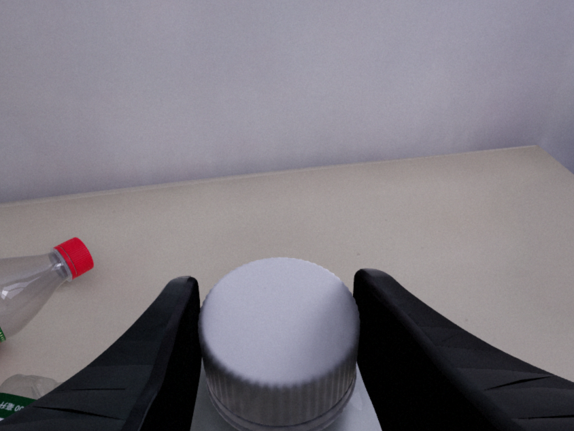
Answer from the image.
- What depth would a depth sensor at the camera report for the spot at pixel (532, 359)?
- 38.3 cm
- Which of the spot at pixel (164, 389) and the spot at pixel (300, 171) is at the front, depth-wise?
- The spot at pixel (164, 389)
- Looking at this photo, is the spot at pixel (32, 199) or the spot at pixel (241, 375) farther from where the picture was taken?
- The spot at pixel (32, 199)
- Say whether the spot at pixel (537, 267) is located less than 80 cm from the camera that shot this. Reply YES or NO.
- YES
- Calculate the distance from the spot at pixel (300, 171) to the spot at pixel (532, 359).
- 29.9 cm
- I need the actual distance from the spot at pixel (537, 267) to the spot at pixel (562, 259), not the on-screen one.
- 3.5 cm
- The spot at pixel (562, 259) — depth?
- 47.5 cm
